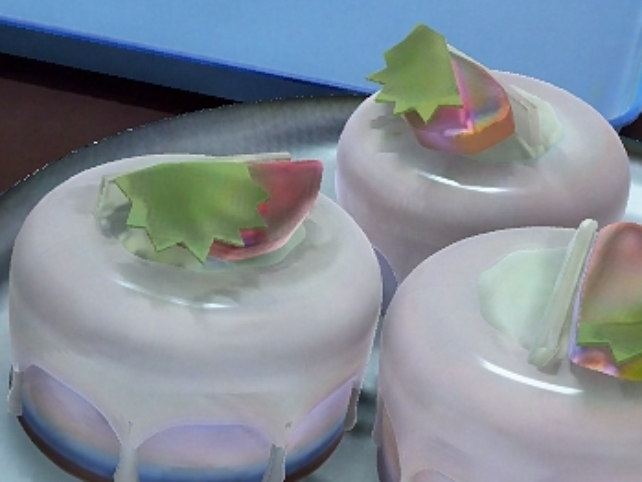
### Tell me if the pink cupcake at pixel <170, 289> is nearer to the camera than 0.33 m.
yes

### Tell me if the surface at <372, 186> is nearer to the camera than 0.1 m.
no

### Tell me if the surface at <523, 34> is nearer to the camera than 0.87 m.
yes

